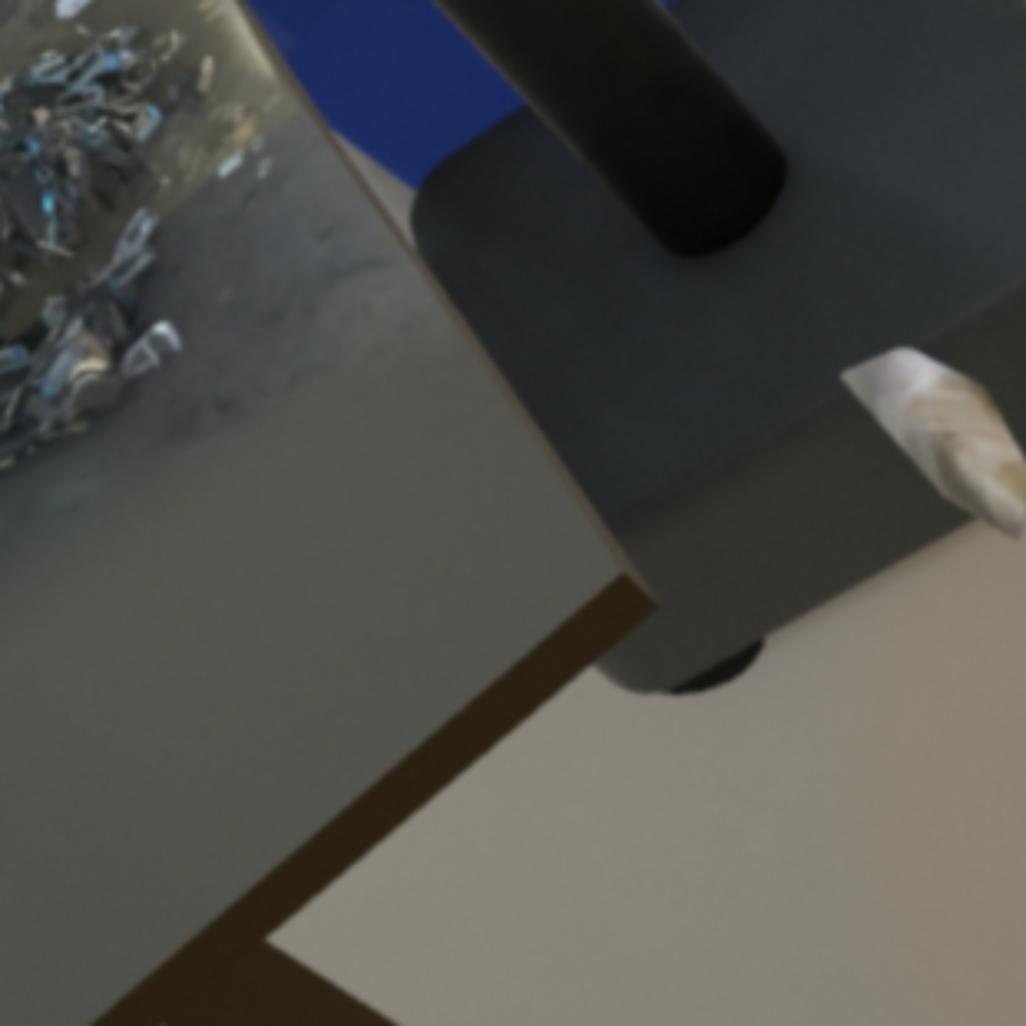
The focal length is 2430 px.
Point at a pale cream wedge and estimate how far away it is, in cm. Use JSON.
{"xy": [948, 421], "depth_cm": 145.6}
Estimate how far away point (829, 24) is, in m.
2.090
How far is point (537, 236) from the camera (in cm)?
219.7
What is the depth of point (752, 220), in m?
2.011
